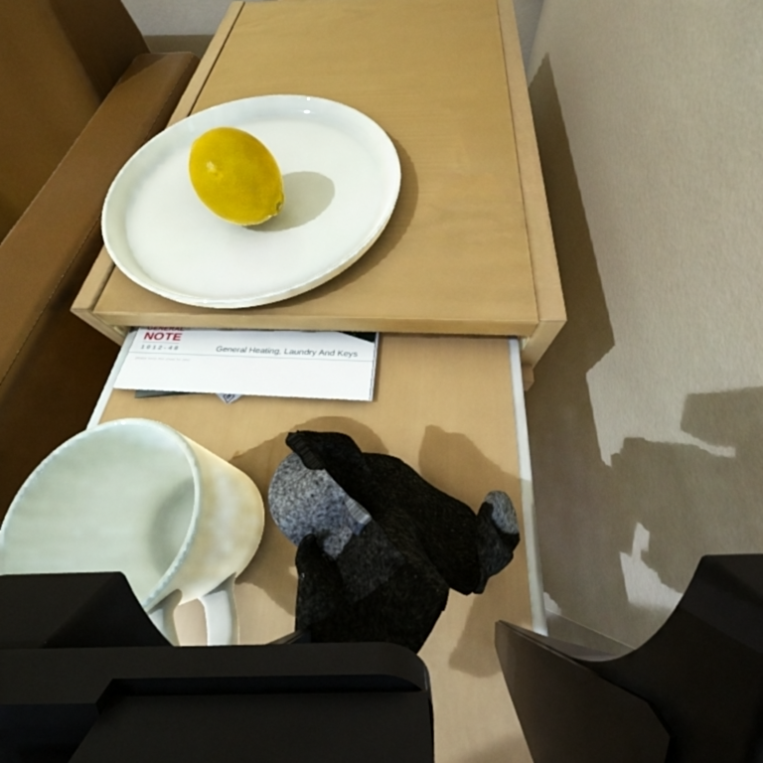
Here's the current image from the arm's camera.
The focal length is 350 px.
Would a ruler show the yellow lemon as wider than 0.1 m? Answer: no
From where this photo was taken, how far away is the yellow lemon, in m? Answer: 0.262 m
